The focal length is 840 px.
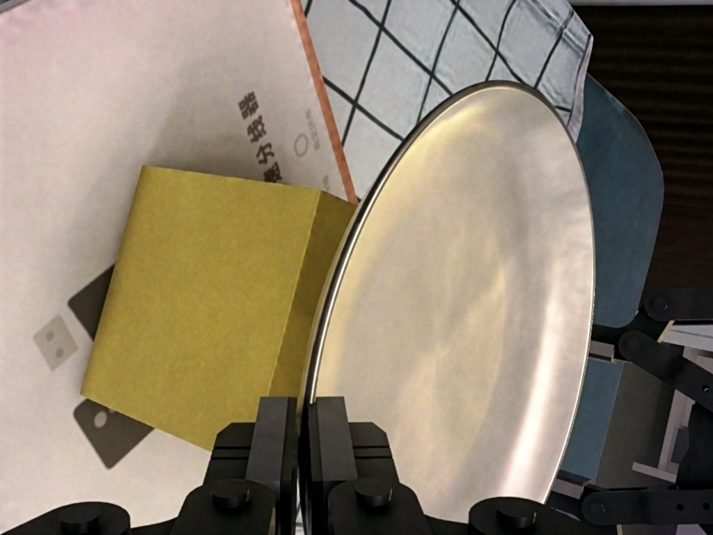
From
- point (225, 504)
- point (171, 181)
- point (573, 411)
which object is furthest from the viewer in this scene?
point (573, 411)

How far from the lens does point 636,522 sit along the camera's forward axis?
31.8 cm

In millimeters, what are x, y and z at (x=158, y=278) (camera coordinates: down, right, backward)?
(3, -54, -230)

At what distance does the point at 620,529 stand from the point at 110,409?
20.4 cm

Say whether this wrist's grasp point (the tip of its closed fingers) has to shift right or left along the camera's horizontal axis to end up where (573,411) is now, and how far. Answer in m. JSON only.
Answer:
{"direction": "right", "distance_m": 0.076}

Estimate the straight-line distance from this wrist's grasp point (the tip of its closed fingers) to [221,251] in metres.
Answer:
0.08

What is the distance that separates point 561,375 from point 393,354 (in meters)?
0.09

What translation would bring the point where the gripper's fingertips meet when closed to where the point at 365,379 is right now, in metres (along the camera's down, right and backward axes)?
(-0.010, 0.012, -0.036)

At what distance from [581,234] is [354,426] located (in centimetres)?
12.5

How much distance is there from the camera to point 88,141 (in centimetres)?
23.0

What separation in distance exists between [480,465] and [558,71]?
33.5cm

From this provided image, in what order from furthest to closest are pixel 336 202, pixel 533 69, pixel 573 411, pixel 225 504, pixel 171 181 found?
pixel 533 69
pixel 573 411
pixel 171 181
pixel 336 202
pixel 225 504

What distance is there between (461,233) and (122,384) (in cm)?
10.1

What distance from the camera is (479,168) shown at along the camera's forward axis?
0.21 meters

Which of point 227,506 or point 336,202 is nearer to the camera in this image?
point 227,506

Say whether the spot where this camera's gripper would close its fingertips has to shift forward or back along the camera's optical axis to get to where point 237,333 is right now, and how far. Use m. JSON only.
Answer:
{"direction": "forward", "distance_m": 0.058}

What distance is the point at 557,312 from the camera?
10.14 inches

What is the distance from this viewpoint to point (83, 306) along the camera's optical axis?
0.778ft

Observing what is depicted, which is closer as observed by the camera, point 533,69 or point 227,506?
point 227,506

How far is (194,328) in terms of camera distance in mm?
218

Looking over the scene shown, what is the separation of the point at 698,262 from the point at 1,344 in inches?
41.07

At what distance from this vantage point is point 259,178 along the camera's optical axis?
0.926 feet

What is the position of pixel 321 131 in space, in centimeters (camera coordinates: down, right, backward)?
(-4.9, -1.3, -30.3)

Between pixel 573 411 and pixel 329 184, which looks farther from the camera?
pixel 329 184

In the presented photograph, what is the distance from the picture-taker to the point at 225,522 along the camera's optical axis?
106mm

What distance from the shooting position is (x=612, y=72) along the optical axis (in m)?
0.91

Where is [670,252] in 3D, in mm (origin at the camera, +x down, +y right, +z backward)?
(-20, 418, -1122)
